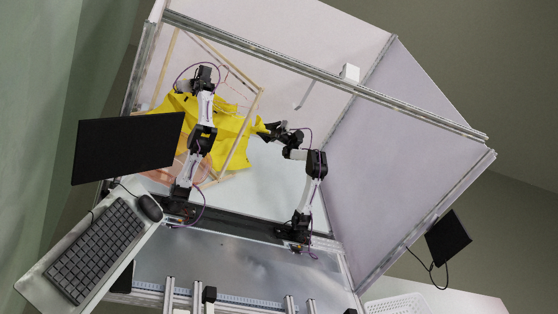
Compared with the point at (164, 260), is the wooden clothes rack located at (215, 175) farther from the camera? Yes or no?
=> Yes.
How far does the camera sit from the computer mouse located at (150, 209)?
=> 1.35 metres, roughly.
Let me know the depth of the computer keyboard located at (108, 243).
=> I'd estimate 1.19 metres.
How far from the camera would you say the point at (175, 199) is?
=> It's about 1.82 metres away.
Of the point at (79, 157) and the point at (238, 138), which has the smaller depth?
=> The point at (79, 157).
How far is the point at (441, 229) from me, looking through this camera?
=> Roughly 1.64 metres.
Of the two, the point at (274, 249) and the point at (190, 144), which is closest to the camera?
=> The closer one is the point at (190, 144).
